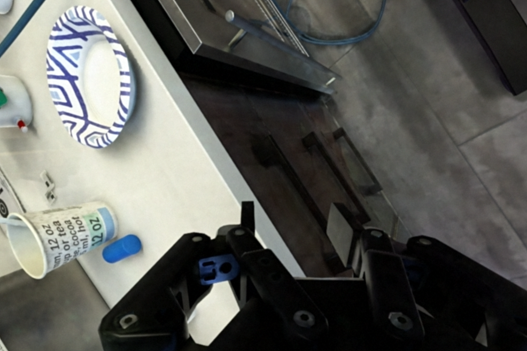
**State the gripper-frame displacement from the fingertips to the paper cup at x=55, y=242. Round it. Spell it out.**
Left by twenty-six centimetres, down by ten centimetres, forward by fourteen centimetres

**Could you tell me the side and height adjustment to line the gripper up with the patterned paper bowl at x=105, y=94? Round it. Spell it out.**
Left by twenty-one centimetres, up by six centimetres

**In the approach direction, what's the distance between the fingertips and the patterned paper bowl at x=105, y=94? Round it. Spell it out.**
Twenty-three centimetres

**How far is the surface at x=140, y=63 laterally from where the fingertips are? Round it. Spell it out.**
Left by fourteen centimetres

